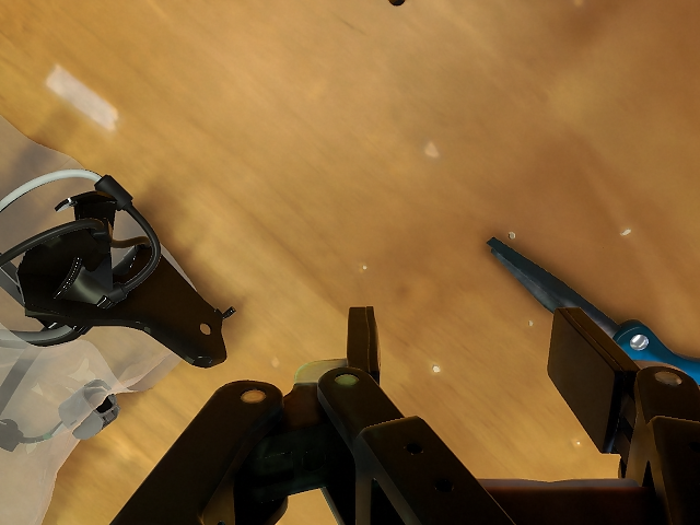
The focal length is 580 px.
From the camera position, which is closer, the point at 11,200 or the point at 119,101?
the point at 11,200

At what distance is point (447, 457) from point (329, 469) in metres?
0.04

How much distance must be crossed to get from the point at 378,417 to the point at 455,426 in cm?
25.4

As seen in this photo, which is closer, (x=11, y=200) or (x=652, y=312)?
(x=11, y=200)

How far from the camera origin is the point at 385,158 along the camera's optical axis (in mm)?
304

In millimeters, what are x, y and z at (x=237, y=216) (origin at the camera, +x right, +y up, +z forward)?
(-61, 25, 317)

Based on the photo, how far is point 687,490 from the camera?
0.08 metres

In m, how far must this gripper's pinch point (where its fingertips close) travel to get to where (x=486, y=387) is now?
0.18

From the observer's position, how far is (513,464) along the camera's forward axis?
13.67 inches

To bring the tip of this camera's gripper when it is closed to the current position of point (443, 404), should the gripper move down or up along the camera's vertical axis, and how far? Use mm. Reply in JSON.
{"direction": "down", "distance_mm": 62}

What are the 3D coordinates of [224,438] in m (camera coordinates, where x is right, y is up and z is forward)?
(-0.021, -0.030, 0.100)

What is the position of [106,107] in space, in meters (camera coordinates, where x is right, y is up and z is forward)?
(-0.128, 0.081, 0.306)

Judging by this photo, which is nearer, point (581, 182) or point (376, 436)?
point (376, 436)

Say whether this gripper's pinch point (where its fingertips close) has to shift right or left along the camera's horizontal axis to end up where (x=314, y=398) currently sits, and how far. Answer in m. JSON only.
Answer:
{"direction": "left", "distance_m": 0.039}

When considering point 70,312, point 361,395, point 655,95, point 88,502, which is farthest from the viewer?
point 88,502

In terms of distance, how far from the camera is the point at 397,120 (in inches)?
11.77

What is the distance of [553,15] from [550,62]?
0.071ft

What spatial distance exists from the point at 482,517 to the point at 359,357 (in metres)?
0.06

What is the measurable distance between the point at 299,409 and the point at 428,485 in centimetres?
4.1

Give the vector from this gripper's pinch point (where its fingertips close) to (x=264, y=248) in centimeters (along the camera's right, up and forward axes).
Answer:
(-7.9, 2.8, 15.3)

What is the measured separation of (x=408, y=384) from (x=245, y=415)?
0.24m

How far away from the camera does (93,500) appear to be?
1.220ft

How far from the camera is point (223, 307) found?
332 mm

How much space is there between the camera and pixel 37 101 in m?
0.31

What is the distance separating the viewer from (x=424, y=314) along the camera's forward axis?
326 millimetres

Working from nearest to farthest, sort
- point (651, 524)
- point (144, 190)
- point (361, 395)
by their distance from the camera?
point (651, 524) → point (361, 395) → point (144, 190)

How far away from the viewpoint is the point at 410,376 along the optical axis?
1.103 feet
